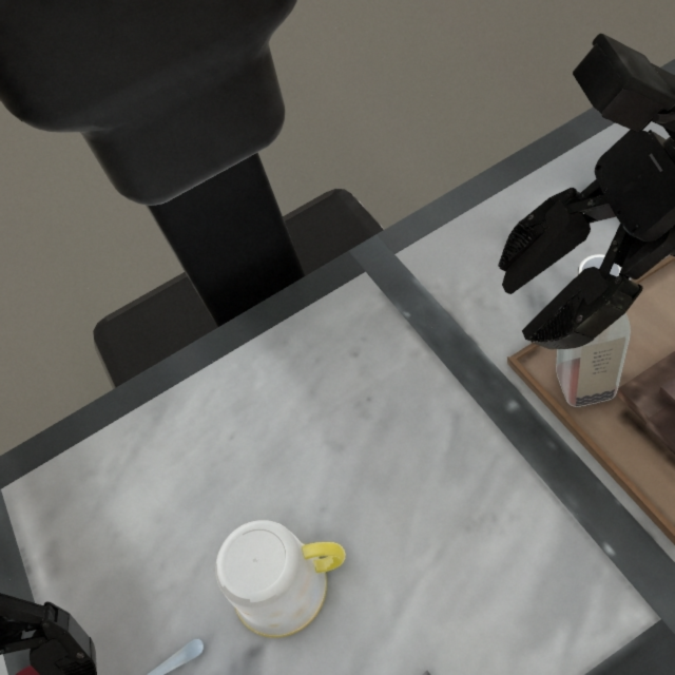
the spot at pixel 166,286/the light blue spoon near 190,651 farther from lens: The spot at pixel 166,286
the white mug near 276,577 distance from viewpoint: 708 mm
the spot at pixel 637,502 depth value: 760 mm
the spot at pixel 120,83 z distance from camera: 555 mm
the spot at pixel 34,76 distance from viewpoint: 519 mm
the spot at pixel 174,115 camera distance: 625 mm
